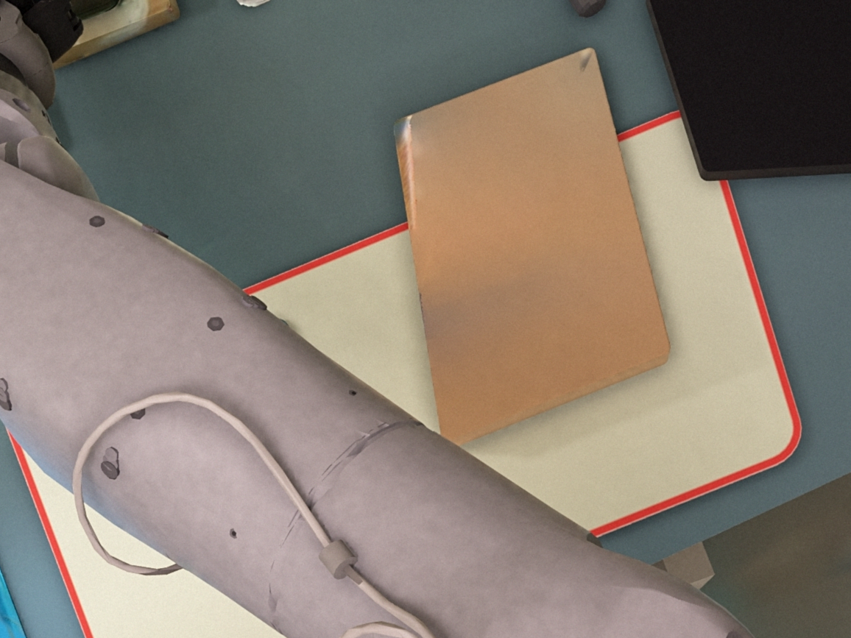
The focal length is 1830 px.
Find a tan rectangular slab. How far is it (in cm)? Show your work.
Pixel: (526, 291)
Edge pixels: (478, 89), (559, 405)
Size in the image = sqrt((559 - 478)**2 + (405 - 89)**2) = 326 px
Real size ~ 18.7 cm
Depth = focal length * real size / size in the image = 1830 * 18.7 / 326 = 105.0 cm
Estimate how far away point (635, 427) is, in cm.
101.9
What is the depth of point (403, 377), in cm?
104.0
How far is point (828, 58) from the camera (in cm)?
102.8
